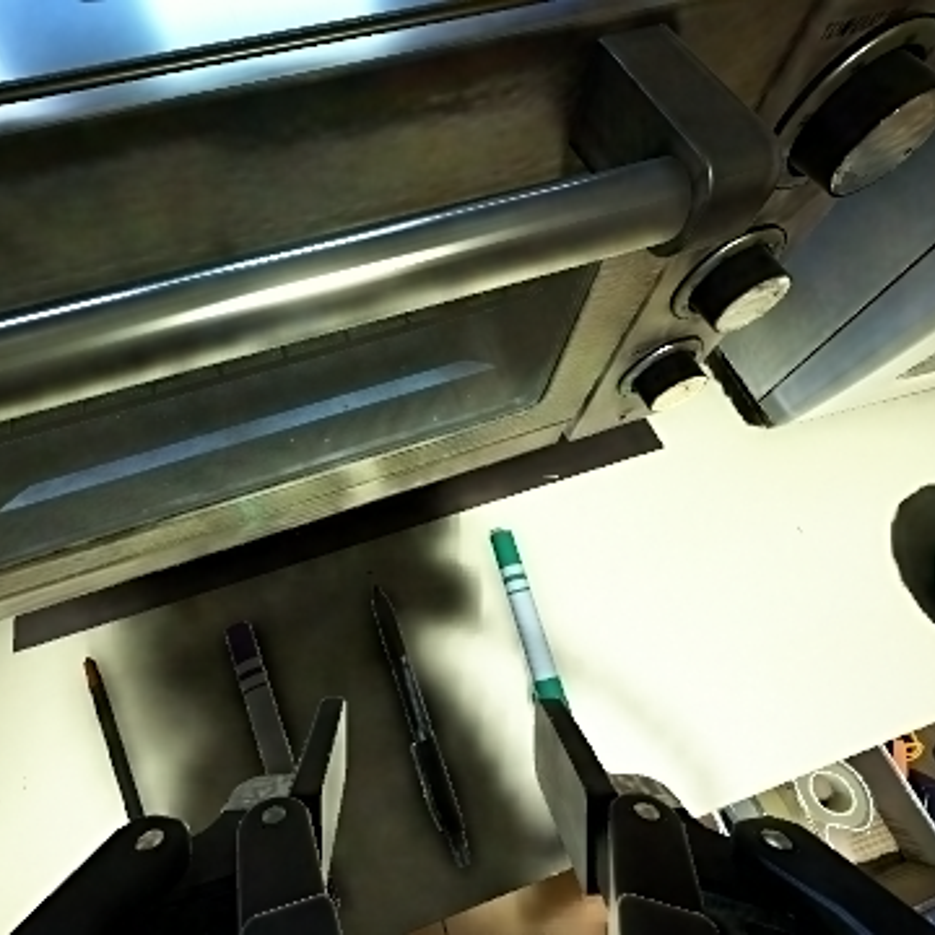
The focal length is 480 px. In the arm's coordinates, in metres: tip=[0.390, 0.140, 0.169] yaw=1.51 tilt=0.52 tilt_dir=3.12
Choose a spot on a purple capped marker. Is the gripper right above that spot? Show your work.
Purple capped marker: at (276, 746)
Where the gripper would land: (431, 713)
Gap right in the picture ≈ -0.081 m
Gap up in the picture ≈ -0.015 m
Picture right, in the arm's axes = (cos(yaw), sin(yaw)) = (cos(1.51), sin(1.51)) = (0.061, 0.998)
Picture up, in the arm's axes = (-sin(yaw), cos(yaw)) = (-0.998, 0.061)
Move = gap right × picture right + gap up × picture up = -0.081 × (0.061, 0.998) + (-0.015) × (-0.998, 0.061) = (0.010, -0.082) m
Goal = tip + move = (0.390, 0.140) + (0.010, -0.082) = (0.400, 0.058) m
Length of the move = √(0.010² + (-0.082)²) = 0.083 m
Lined up (within 0.02 m)? 0.083 ≥ 0.02, so no
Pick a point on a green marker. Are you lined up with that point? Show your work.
Green marker: at (525, 614)
Where the gripper would land: (431, 713)
Gap right in the picture ≈ 0.055 m
Gap up in the picture ≈ 0.050 m
Picture right, in the arm's axes = (cos(yaw), sin(yaw)) = (cos(1.51), sin(1.51)) = (0.061, 0.998)
Picture up, in the arm's axes = (-sin(yaw), cos(yaw)) = (-0.998, 0.061)
Move = gap right × picture right + gap up × picture up = 0.055 × (0.061, 0.998) + 0.050 × (-0.998, 0.061) = (-0.047, 0.058) m
Goal = tip + move = (0.390, 0.140) + (-0.047, 0.058) = (0.343, 0.198) m
Length of the move = √((-0.047)² + 0.058²) = 0.075 m
Lined up (within 0.02 m)? 0.075 ≥ 0.02, so no
